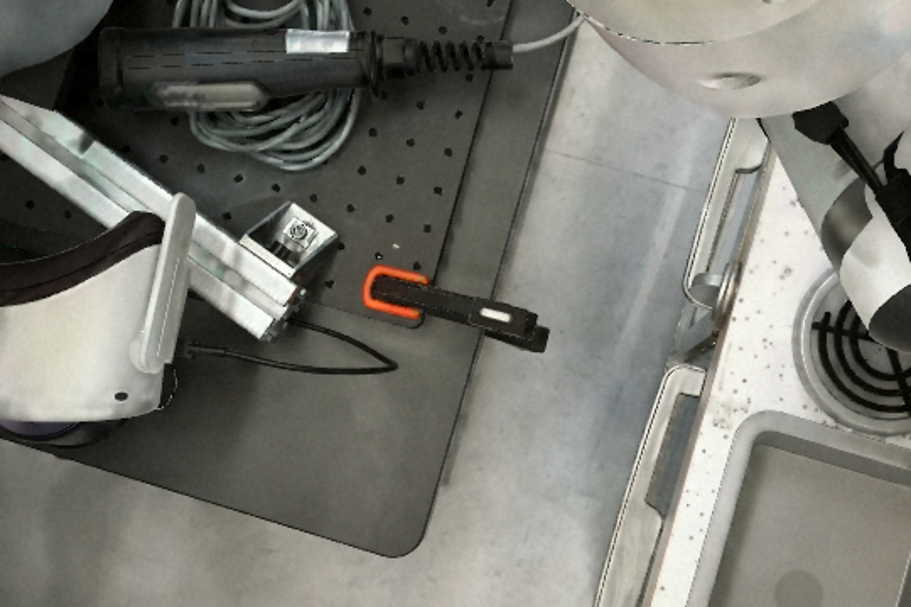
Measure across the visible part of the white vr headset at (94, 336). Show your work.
Actual size ≈ 9.6 cm
Opposite edges: (94, 238), (94, 421)
Size in pixels = 421 - 238 = 183 px
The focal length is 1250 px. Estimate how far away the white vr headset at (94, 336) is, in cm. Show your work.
Distance from the camera = focal length × actual size / size in pixels = 1250 × 9.6 / 183 = 65.6 cm
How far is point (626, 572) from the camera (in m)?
1.044
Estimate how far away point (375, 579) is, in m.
1.485
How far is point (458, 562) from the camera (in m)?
1.483
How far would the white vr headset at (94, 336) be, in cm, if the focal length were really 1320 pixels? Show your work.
Distance from the camera = focal length × actual size / size in pixels = 1320 × 9.6 / 183 = 69.2 cm
